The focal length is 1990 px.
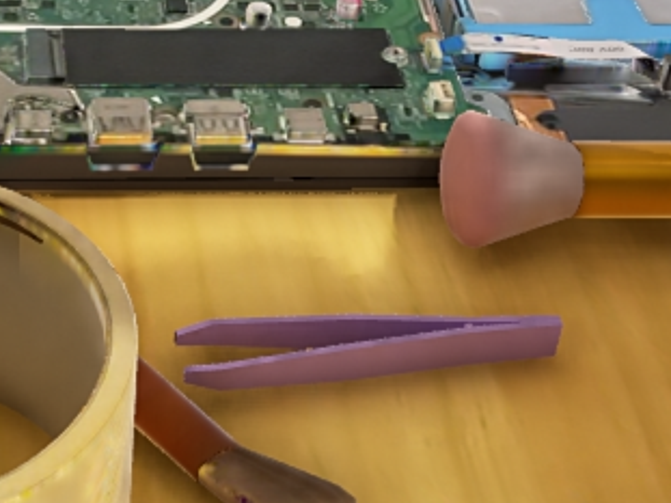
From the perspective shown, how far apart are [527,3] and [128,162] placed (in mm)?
112

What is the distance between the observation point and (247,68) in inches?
17.69

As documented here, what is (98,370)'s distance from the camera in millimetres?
339

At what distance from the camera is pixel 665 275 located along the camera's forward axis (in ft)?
1.415

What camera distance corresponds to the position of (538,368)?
40.3cm

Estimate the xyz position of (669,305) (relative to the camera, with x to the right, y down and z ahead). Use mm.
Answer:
(70, 11, 424)

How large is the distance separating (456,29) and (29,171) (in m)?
0.112

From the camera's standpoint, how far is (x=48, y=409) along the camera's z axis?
36.7 cm

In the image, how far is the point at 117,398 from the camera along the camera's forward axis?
0.311m

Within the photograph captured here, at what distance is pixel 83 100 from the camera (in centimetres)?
43.3

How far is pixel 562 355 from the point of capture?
16.03 inches

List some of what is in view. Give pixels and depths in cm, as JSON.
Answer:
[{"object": "large pink brush", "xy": [518, 182], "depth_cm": 41.4}, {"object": "purple tweezers", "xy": [445, 346], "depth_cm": 39.5}]

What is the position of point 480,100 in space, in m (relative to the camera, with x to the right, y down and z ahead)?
(0.033, -0.034, 0.457)

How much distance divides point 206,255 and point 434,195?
0.186 ft
